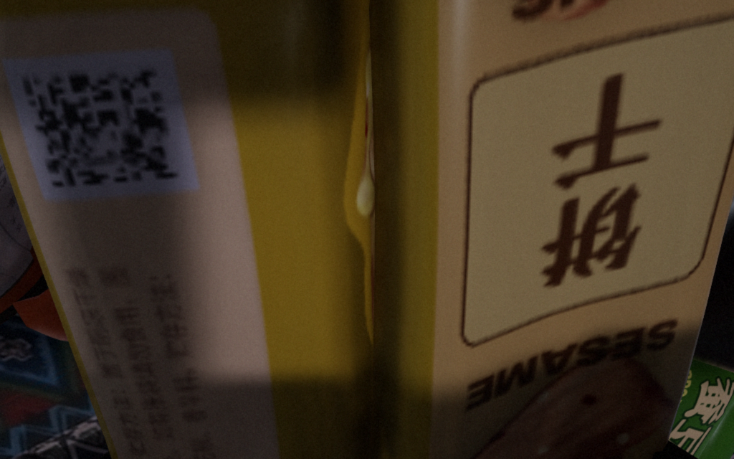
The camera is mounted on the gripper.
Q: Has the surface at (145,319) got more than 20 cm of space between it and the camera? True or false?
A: False.
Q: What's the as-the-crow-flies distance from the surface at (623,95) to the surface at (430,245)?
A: 2.6 cm.
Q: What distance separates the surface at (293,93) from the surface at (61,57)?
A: 2.0 cm.
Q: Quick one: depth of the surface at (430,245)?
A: 7.2 cm.
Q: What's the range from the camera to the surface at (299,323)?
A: 7.6 cm.
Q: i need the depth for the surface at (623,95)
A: 7.2 cm.
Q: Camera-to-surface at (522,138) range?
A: 7.0 cm.
